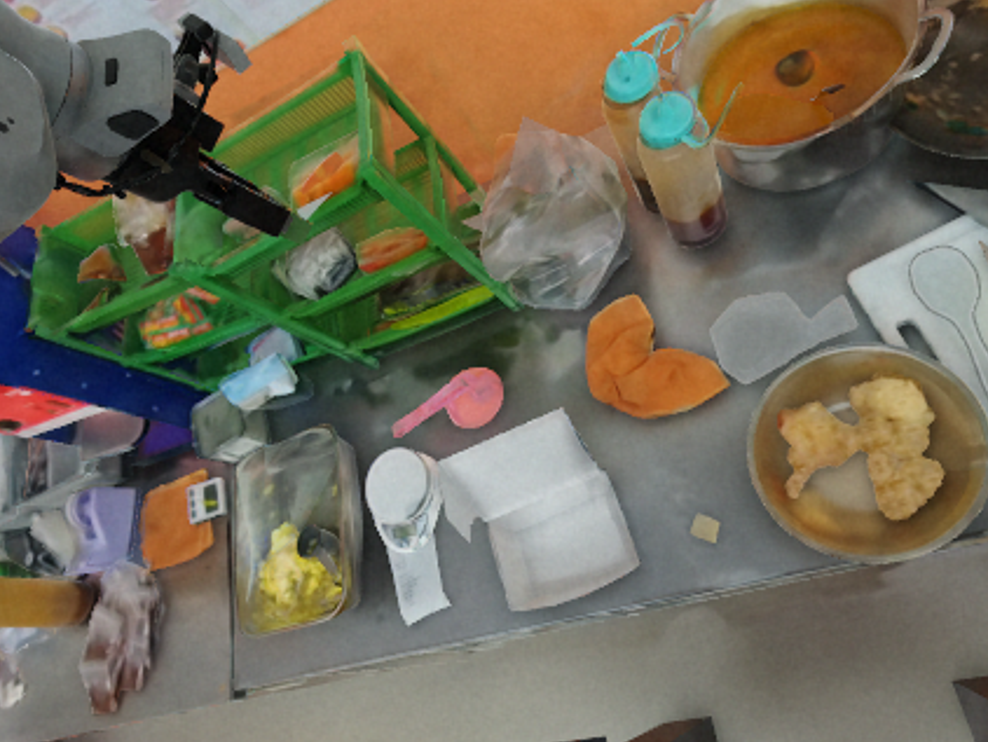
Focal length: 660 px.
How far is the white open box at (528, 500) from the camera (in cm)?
83.8
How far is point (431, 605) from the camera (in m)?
0.930
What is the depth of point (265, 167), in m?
0.863
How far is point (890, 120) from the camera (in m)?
0.798
